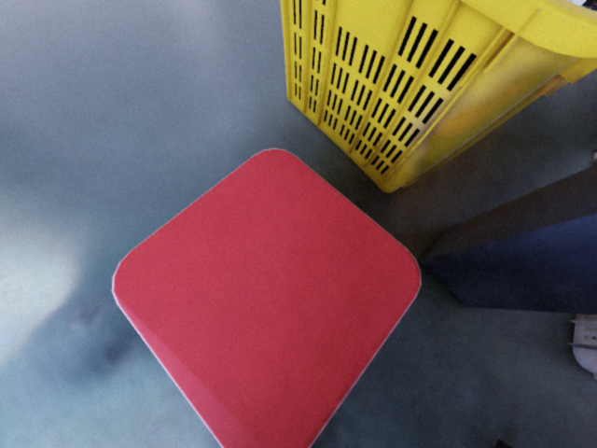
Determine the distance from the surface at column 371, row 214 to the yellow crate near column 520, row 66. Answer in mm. 355 millimetres
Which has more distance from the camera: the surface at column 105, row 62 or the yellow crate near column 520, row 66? the surface at column 105, row 62
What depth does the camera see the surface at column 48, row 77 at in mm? 659 millimetres
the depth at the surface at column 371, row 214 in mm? 548 millimetres
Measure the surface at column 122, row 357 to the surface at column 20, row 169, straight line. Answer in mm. 581 millimetres
